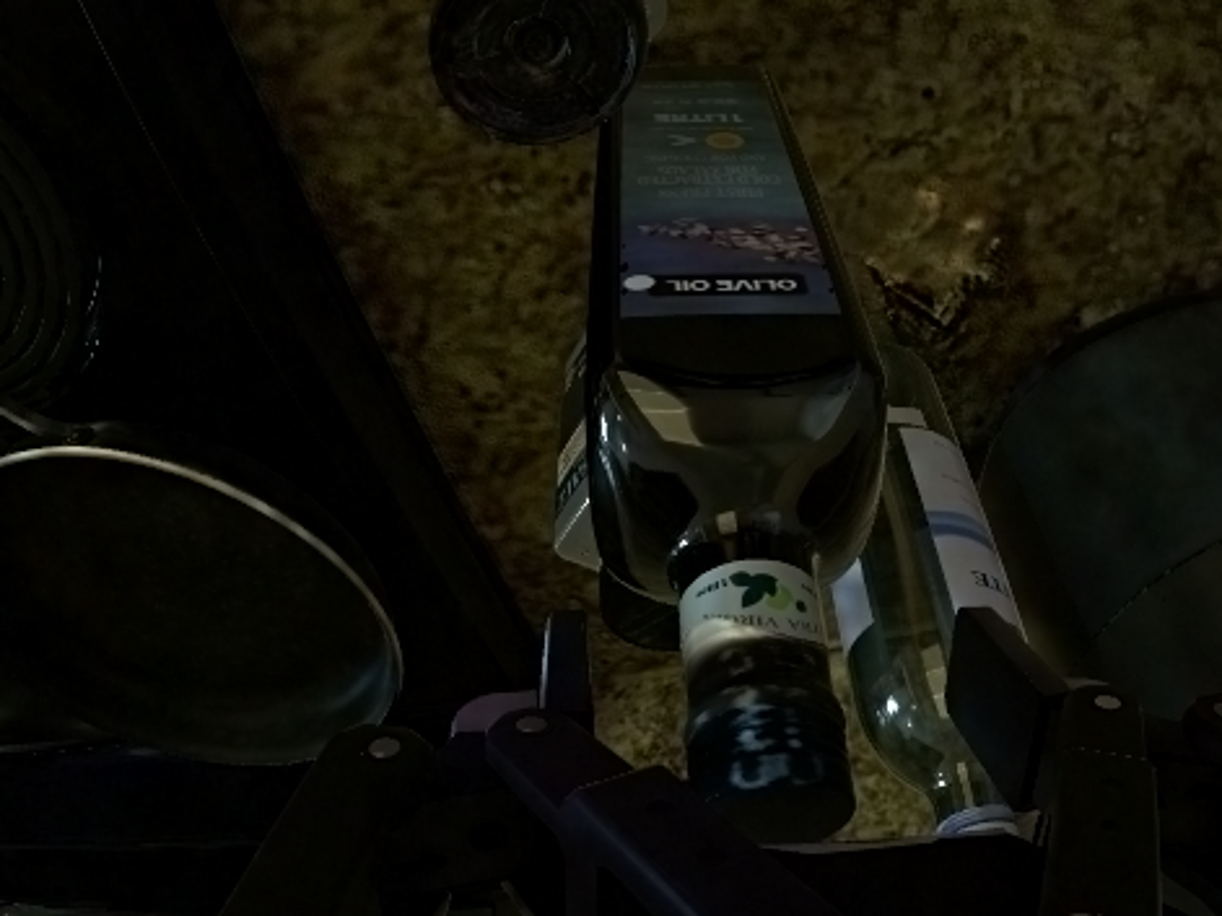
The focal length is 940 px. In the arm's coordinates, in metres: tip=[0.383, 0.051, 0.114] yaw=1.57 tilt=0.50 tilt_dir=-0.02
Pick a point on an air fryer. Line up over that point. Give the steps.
Air fryer: at (1127, 470)
Spot straight below the gripper: (747, 466)
Offset right in the picture ≈ 0.192 m
Offset up in the picture ≈ -0.106 m
Picture right, in the arm's axes = (cos(yaw), sin(yaw)) = (cos(1.57), sin(1.57)) = (0.001, 1.000)
Picture up, in the arm's axes = (-sin(yaw), cos(yaw)) = (-1.000, 0.001)
Move = offset right · picture right + offset up · picture up = 0.192 · (0.001, 1.000) + (-0.106) · (-1.000, 0.001) = (0.106, 0.192) m
Goal = tip + move = (0.383, 0.051) + (0.106, 0.192) = (0.489, 0.243) m
Distance to move = √(0.106² + 0.192²) = 0.219 m
Lined up before moving (within 0.02 m)? 0.219 ≥ 0.02, so no
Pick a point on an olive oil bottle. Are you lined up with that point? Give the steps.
Olive oil bottle: at (696, 260)
Spot straight below the gripper: (747, 466)
Offset right in the picture ≈ -0.008 m
Offset up in the picture ≈ 0.011 m
Picture right, in the arm's axes = (cos(yaw), sin(yaw)) = (cos(1.57), sin(1.57)) = (0.001, 1.000)
Picture up, in the arm's axes = (-sin(yaw), cos(yaw)) = (-1.000, 0.001)
Move = offset right · picture right + offset up · picture up = -0.008 · (0.001, 1.000) + 0.011 · (-1.000, 0.001) = (-0.011, -0.008) m
Goal = tip + move = (0.383, 0.051) + (-0.011, -0.008) = (0.372, 0.043) m
Distance to move = √((-0.011)² + (-0.008)²) = 0.014 m
Lined up (within 0.02 m)? 0.014 < 0.02, so yes
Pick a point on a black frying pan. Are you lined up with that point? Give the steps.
Black frying pan: at (211, 561)
Spot straight below the gripper: (747, 466)
Offset right in the picture ≈ -0.247 m
Offset up in the picture ≈ -0.229 m
Picture right, in the arm's axes = (cos(yaw), sin(yaw)) = (cos(1.57), sin(1.57)) = (0.001, 1.000)
Picture up, in the arm's axes = (-sin(yaw), cos(yaw)) = (-1.000, 0.001)
Move = offset right · picture right + offset up · picture up = -0.247 · (0.001, 1.000) + (-0.229) · (-1.000, 0.001) = (0.229, -0.247) m
Goal = tip + move = (0.383, 0.051) + (0.229, -0.247) = (0.612, -0.196) m
Distance to move = √(0.229² + (-0.247)²) = 0.337 m
Lined up (within 0.02 m)? 0.337 ≥ 0.02, so no
